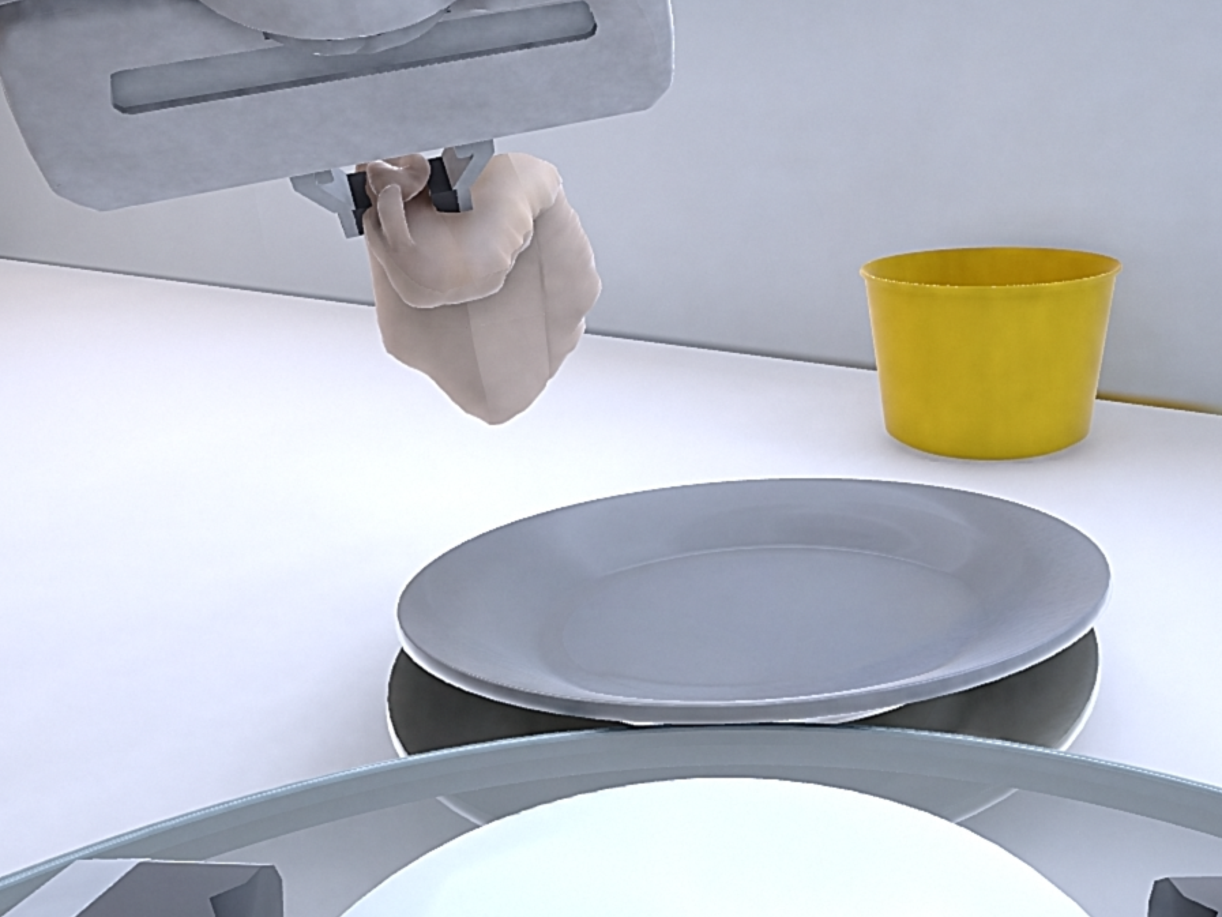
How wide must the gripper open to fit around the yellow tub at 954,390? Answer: I'd estimate 12 cm.
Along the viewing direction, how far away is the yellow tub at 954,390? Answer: 54 cm from the camera.
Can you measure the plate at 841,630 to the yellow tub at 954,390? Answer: It's about 24 cm.
